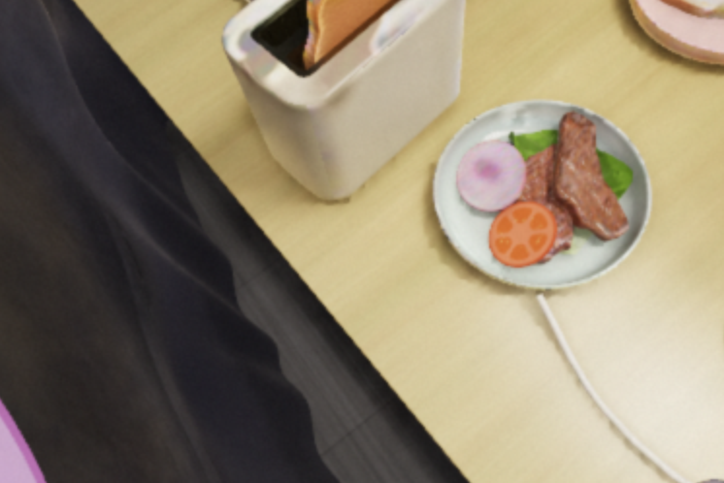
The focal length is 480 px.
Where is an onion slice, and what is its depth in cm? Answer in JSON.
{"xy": [499, 167], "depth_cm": 50.8}
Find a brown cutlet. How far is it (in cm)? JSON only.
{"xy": [575, 189], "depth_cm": 47.4}
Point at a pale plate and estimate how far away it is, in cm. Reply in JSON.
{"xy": [464, 231], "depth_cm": 50.8}
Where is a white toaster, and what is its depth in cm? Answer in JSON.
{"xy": [330, 144], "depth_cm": 43.6}
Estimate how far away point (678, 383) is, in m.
0.442
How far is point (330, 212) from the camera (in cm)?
53.6
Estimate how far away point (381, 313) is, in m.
0.494
